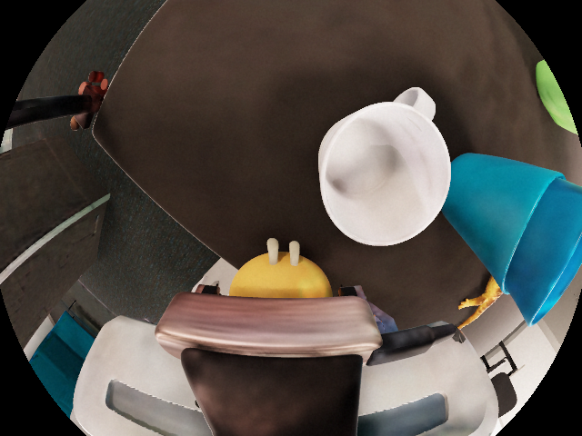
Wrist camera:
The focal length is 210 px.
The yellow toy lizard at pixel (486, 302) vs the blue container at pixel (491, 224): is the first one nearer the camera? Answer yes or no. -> No.
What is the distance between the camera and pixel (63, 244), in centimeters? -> 49.0 centimeters.
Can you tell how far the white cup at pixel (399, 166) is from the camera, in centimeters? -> 11.5 centimeters.
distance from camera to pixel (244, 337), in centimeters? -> 5.8 centimeters.
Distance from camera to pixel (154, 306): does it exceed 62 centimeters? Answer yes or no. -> Yes.
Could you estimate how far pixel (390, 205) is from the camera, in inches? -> 4.4 inches.
